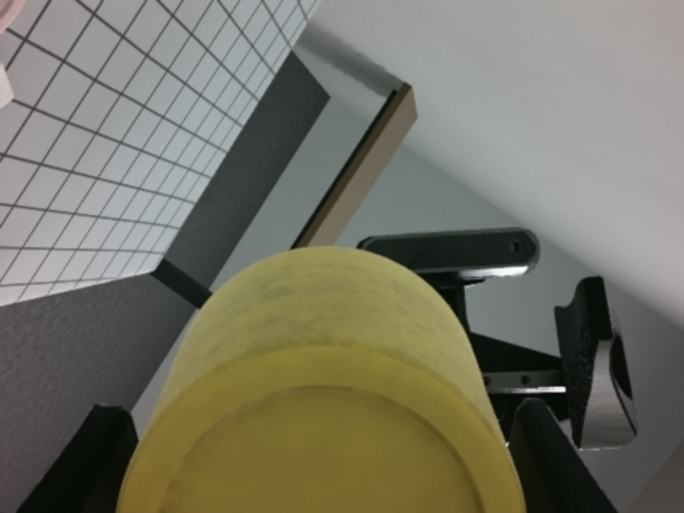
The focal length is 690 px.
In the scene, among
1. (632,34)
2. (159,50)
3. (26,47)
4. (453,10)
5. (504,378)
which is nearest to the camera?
(504,378)

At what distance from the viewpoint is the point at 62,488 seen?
93 millimetres

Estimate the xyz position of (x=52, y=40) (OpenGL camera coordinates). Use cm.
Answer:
(-19.2, 14.3, -45.5)

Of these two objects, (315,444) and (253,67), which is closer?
(315,444)

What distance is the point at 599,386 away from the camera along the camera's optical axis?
220 mm

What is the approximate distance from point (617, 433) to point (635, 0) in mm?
607

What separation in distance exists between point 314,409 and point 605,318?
136mm

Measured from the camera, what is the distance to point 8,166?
496 millimetres

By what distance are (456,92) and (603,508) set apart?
1729 mm

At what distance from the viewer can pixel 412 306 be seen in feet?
0.414

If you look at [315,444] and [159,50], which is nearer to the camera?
[315,444]

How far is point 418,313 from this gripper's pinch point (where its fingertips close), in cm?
2.8

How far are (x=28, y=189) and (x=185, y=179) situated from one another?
0.291 m

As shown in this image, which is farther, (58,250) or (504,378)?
(58,250)

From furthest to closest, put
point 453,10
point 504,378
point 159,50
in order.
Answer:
1. point 453,10
2. point 159,50
3. point 504,378

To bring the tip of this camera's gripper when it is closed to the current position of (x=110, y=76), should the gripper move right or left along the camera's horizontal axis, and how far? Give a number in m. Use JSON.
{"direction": "left", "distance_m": 0.180}

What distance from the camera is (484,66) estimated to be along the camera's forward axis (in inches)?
52.22

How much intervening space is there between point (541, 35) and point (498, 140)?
1046 millimetres

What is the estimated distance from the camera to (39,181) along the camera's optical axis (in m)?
0.543

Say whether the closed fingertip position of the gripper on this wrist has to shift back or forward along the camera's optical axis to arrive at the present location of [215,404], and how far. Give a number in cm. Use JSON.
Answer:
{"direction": "back", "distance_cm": 2.8}

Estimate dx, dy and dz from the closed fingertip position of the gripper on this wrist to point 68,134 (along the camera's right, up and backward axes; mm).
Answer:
(-211, 127, -424)

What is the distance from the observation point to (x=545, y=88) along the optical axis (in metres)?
1.209

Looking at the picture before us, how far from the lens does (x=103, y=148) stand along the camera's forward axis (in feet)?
1.974

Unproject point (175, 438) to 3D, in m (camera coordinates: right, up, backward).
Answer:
(-0.021, -0.023, -0.088)

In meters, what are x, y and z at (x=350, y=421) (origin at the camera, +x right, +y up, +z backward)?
(0.001, -0.022, -0.090)

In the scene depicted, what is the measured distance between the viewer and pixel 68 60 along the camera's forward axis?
48.3 centimetres

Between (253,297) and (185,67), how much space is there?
0.565 meters
